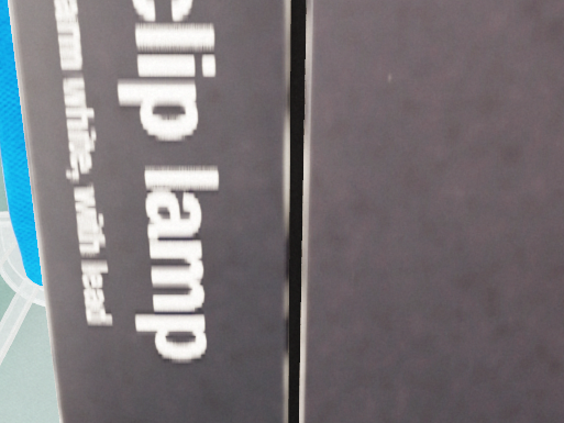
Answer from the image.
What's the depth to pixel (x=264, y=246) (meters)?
about 0.075 m
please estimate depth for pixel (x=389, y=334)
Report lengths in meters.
about 0.079 m
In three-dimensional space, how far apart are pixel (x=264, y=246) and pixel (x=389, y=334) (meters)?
about 0.013 m
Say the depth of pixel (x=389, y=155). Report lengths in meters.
about 0.072 m
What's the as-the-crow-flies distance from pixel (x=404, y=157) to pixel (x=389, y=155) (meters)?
about 0.001 m
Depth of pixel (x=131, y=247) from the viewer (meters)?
about 0.075 m
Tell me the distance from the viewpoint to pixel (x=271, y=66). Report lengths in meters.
about 0.070 m
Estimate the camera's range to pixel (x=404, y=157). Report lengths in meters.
about 0.072 m
